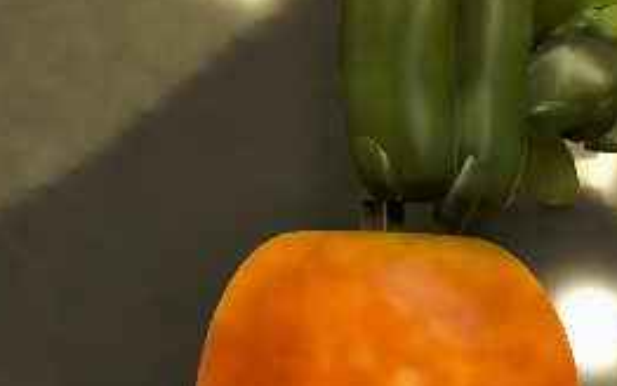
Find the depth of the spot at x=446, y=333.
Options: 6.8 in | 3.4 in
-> 3.4 in
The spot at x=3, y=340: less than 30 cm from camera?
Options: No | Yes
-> Yes
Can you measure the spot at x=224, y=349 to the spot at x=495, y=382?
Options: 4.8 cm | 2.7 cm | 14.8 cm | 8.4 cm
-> 2.7 cm
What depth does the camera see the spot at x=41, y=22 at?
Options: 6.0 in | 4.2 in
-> 6.0 in
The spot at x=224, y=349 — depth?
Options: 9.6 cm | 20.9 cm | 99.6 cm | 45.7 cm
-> 9.6 cm
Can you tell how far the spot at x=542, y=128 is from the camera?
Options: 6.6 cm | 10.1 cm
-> 10.1 cm
